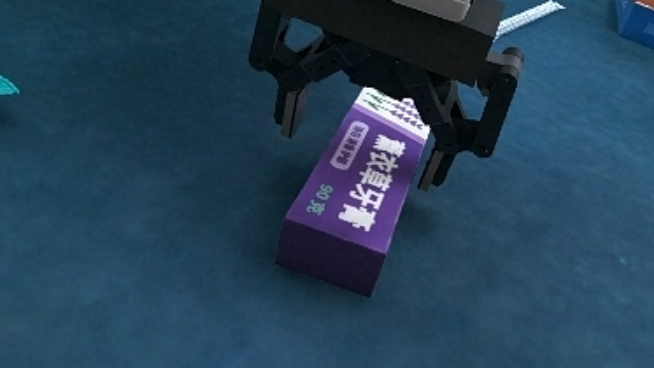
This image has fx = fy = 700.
Input: Along the viewing direction, how far away is the point at (x=432, y=11)?
Options: 517mm | 253mm | 123mm | 60mm
Output: 253mm
Input: The point at (x=453, y=49) or the point at (x=363, y=260), which one's closer?
Options: the point at (x=453, y=49) | the point at (x=363, y=260)
Output: the point at (x=453, y=49)
Input: Which has the larger distance to the camera, the purple toothpaste box at pixel (x=335, y=240) or the point at (x=327, y=6)?
Options: the point at (x=327, y=6) | the purple toothpaste box at pixel (x=335, y=240)
Output: the purple toothpaste box at pixel (x=335, y=240)
Input: Between the point at (x=426, y=58) and the point at (x=390, y=137), which is further from where the shot was taken?
Options: the point at (x=390, y=137) | the point at (x=426, y=58)
Output: the point at (x=390, y=137)
